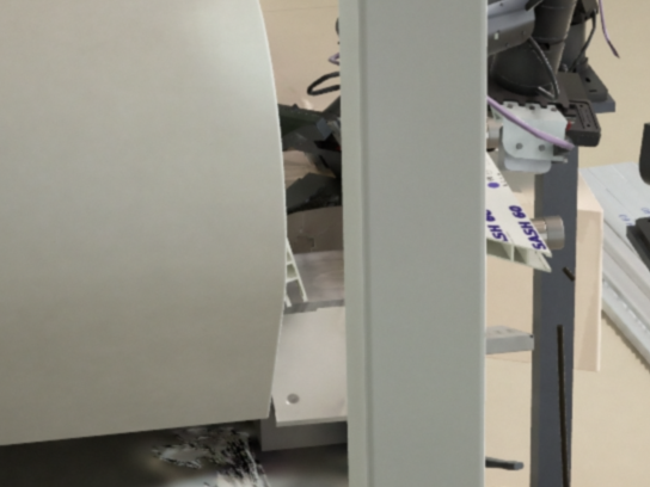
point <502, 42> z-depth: 2.14 meters.
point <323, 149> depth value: 2.59 meters.
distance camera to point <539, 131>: 2.12 meters.
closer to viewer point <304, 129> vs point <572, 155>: Point <304, 129>.
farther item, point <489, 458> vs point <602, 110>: Point <602, 110>.
